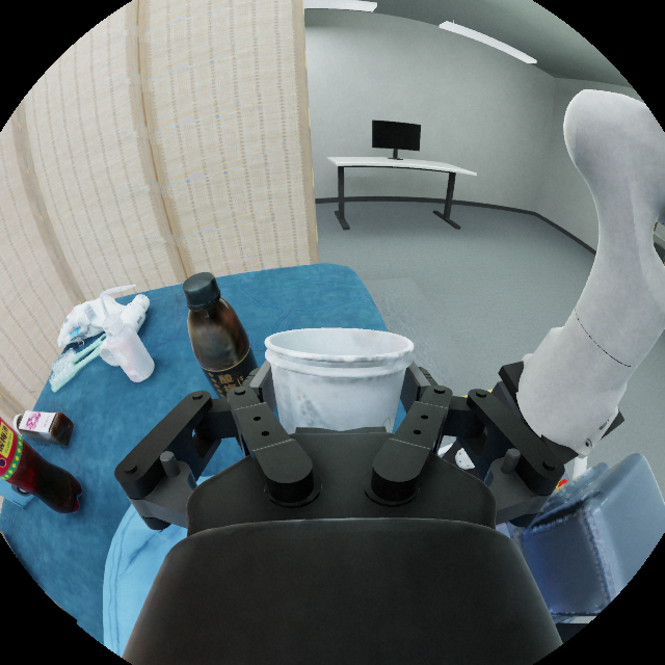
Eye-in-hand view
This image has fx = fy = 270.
Depth reading at the white plastic package near (x=86, y=320)? Tell me briefly.
Looks like 40.2 cm.
is the translucent squeeze bottle near (x=120, y=334) nearer to camera compared to the surface at (x=167, y=532)
True or false?
false
Distance from camera: which is greater, the surface at (x=148, y=554) or the surface at (x=569, y=423)? Tell me briefly.
The surface at (x=569, y=423), by depth.
52 cm: is the dark brown drink bottle near (x=216, y=336) farther than that from the camera? True or false?
false
How much farther away does the surface at (x=120, y=319) sit than the surface at (x=314, y=379)? Tell me briefly.
It's 18.8 cm deeper.
In terms of distance to the camera, which is greater: the surface at (x=468, y=405) or the surface at (x=624, y=333)? Tell me briefly.
That would be the surface at (x=624, y=333).
Report the point-to-point distance between the translucent squeeze bottle near (x=120, y=334) and the white plastic package near (x=86, y=320). Tell me briefly.
25.5 cm
Judging from the image, how far is the surface at (x=468, y=405) from the dark brown drink bottle near (x=216, y=336)? Tell me briefly.
They're about 19.5 cm apart.
